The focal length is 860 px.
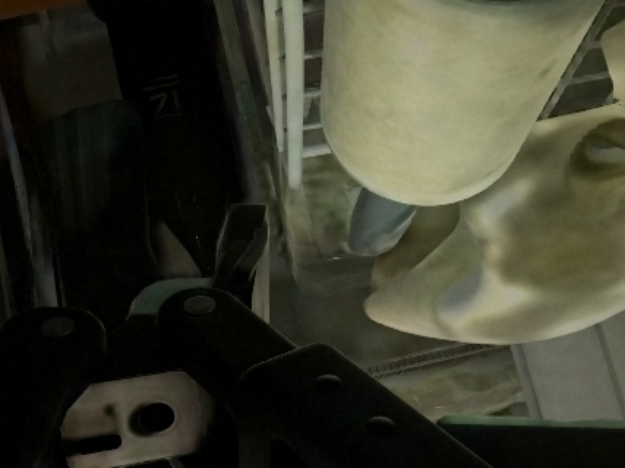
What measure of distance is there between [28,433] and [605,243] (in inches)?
9.08

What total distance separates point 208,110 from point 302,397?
2027mm

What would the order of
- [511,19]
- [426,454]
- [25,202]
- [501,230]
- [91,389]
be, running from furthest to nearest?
[25,202]
[501,230]
[511,19]
[91,389]
[426,454]

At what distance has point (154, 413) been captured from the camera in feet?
0.384

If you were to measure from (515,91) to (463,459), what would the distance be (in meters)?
0.124

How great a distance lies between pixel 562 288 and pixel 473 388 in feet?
4.137

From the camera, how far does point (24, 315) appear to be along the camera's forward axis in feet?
0.378

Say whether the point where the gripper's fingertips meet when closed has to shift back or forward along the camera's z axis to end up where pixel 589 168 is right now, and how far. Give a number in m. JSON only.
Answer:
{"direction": "forward", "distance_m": 0.134}

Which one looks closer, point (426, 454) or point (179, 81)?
point (426, 454)

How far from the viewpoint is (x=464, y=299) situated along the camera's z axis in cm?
32.3

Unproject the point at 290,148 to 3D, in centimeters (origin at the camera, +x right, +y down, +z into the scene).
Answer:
(-0.8, -3.0, 30.2)

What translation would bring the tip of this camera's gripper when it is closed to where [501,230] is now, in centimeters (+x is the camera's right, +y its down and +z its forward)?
(3.4, -0.1, 12.4)

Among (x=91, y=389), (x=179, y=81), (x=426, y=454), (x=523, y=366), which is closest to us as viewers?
(x=426, y=454)

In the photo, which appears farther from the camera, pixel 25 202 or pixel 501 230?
pixel 25 202

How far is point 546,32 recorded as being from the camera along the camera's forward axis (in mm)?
170

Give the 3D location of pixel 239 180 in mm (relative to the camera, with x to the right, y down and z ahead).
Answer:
(-177, -129, 2074)

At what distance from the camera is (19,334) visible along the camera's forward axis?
111 millimetres

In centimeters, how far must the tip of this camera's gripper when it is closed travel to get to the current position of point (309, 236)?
137.5

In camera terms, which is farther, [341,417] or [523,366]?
[523,366]

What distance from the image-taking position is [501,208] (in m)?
0.297

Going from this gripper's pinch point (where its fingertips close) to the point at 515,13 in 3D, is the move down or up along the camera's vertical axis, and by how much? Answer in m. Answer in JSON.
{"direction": "up", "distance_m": 0.040}

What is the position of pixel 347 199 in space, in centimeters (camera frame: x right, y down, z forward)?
(6.4, -6.3, 157.4)

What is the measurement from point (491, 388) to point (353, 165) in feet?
4.420

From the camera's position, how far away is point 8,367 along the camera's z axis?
0.104 m

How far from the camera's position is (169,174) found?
6.438 ft

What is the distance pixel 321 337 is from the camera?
2134 millimetres

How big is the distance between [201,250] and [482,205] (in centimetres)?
170.8
